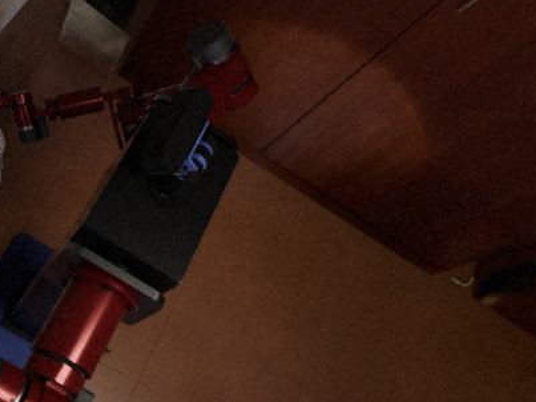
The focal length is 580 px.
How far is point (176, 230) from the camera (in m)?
0.964
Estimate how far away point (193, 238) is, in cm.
97.3
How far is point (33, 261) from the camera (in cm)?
196.7
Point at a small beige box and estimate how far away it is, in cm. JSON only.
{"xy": [88, 25], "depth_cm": 226.1}
